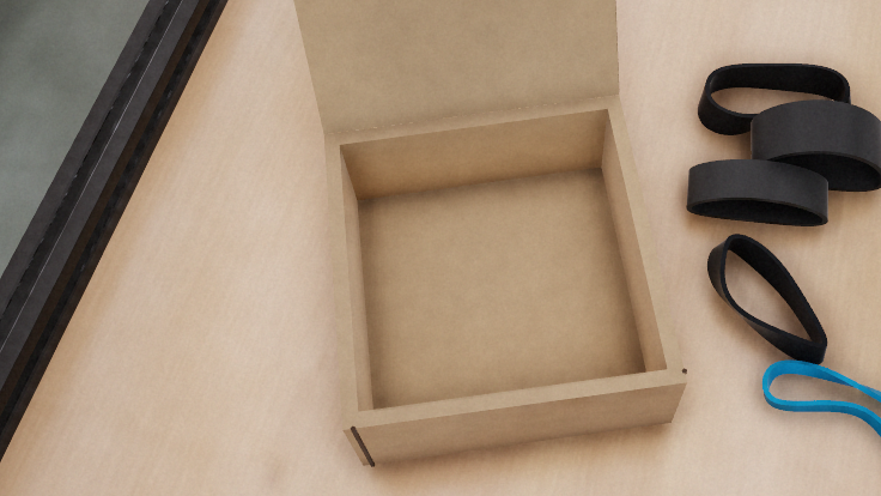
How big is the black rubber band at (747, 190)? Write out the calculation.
True size ≈ 5.1 cm
Edge pixels: (688, 185), (828, 197)
Size in the image = √((828 − 688)² + (197 − 185)²) = 141 px
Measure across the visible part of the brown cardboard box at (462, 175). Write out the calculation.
True size ≈ 10.3 cm
Edge pixels: (328, 193), (633, 153)
Size in the image = √((633 − 328)² + (193 − 153)²) = 308 px
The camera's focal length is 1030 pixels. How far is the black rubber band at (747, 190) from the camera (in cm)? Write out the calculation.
Distance from the camera = focal length × true size / size in the image = 1030 × 5.1 / 141 = 37.3 cm
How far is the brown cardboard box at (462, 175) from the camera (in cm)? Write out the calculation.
Distance from the camera = focal length × true size / size in the image = 1030 × 10.3 / 308 = 34.4 cm
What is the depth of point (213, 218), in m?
0.386
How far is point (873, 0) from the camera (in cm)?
42.6
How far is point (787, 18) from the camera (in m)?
0.423
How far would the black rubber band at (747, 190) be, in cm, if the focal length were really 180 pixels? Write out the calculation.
Distance from the camera = focal length × true size / size in the image = 180 × 5.1 / 141 = 6.5 cm
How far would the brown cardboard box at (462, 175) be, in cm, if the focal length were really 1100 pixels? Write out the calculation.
Distance from the camera = focal length × true size / size in the image = 1100 × 10.3 / 308 = 36.8 cm
